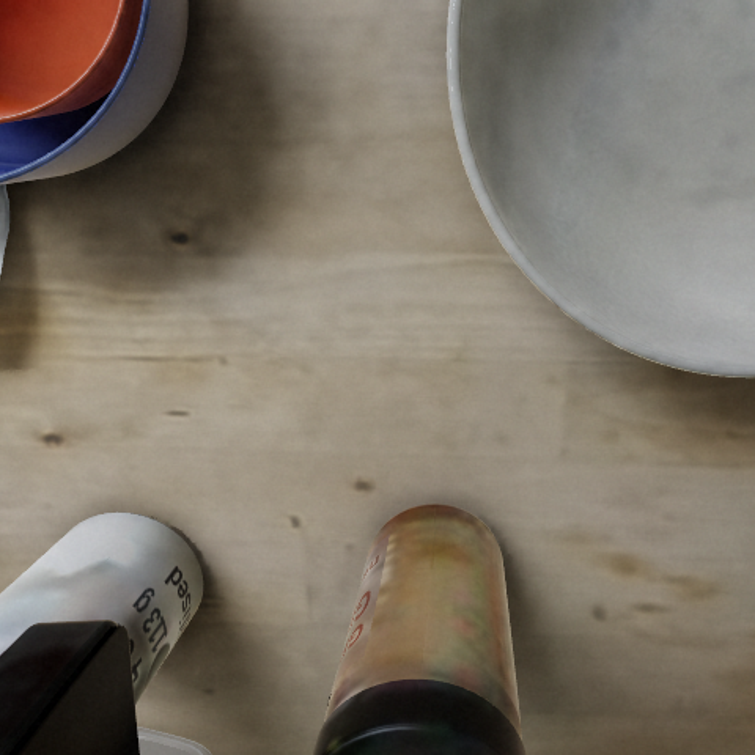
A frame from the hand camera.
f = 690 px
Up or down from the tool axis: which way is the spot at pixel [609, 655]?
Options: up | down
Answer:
down
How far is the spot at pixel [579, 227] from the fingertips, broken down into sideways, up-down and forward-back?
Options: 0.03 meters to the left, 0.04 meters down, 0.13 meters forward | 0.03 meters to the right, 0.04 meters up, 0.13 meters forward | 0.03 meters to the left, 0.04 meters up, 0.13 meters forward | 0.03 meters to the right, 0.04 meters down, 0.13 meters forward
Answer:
0.03 meters to the right, 0.04 meters up, 0.13 meters forward
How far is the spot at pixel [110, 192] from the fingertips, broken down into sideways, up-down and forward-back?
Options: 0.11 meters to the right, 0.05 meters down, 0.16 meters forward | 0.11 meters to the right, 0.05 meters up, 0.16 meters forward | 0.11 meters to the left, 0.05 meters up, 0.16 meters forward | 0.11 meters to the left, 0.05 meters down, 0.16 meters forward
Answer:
0.11 meters to the left, 0.05 meters up, 0.16 meters forward
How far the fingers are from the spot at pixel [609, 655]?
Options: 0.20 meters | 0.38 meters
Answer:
0.20 meters
